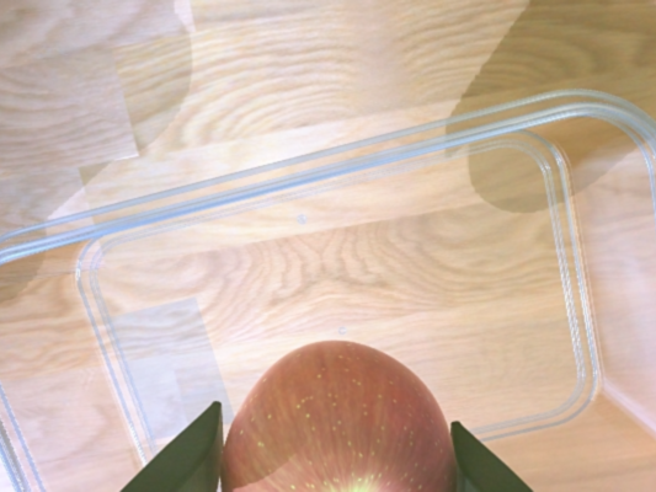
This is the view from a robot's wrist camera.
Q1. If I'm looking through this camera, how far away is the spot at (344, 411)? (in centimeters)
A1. Around 14.8 cm.

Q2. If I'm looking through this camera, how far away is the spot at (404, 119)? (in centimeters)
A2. Around 26.7 cm.

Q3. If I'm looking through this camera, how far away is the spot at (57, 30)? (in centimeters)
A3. Around 26.3 cm.

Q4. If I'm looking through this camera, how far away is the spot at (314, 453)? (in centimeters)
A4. Around 14.2 cm.

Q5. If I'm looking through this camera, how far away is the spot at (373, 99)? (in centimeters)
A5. Around 26.6 cm.

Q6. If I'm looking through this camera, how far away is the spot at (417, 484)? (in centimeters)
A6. Around 14.3 cm.

